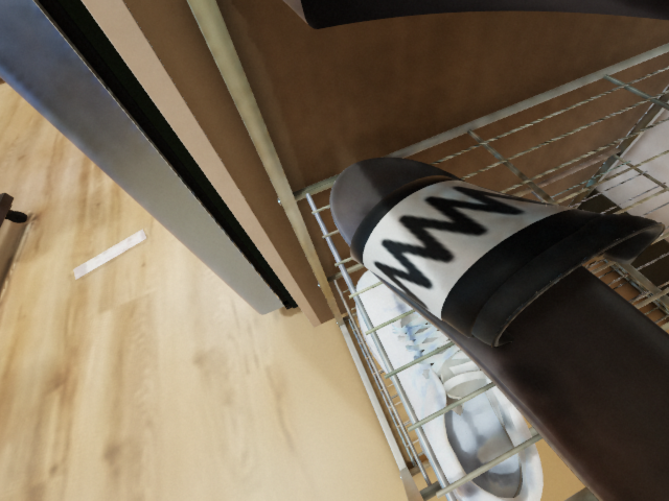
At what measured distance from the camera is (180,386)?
0.616 m

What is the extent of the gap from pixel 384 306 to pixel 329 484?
0.364 meters

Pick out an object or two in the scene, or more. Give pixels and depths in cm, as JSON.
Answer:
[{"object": "black sandal", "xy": [640, 433], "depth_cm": 12.9}, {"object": "fridge door", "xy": [74, 87], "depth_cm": 21.2}]

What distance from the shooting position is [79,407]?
628mm

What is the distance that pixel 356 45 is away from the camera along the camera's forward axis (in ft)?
0.722

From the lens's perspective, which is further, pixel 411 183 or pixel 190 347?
pixel 190 347

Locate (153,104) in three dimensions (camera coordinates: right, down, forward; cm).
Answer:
(-14.5, -11.8, 23.5)

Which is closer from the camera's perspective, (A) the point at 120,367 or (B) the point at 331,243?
(B) the point at 331,243

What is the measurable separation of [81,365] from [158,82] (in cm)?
76.6

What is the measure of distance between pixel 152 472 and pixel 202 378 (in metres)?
0.167

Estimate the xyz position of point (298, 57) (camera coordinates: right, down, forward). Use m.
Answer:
(-0.026, -0.145, 0.213)

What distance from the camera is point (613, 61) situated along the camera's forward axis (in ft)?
1.110

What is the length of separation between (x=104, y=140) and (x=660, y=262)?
2.985ft

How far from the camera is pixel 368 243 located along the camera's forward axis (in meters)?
0.184

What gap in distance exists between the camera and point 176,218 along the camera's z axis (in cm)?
32.6

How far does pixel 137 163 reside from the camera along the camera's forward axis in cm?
26.6

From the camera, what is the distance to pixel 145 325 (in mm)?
710

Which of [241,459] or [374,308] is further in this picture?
[241,459]
